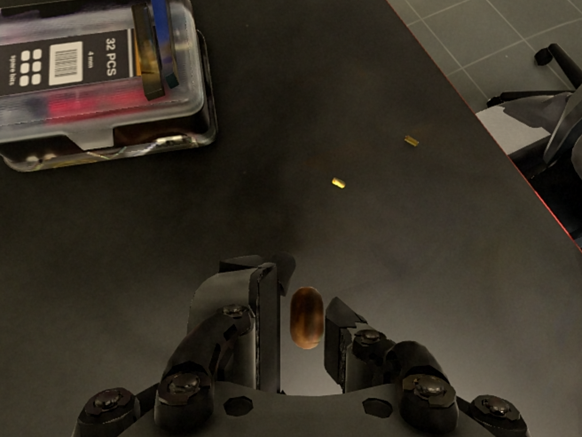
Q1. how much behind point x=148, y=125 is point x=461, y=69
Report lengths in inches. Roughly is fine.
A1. 41

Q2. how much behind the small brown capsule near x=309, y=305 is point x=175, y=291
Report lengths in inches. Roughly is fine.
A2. 4

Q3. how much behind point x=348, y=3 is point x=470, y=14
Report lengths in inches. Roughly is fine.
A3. 42

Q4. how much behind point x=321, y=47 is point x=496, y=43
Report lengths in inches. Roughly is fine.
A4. 40

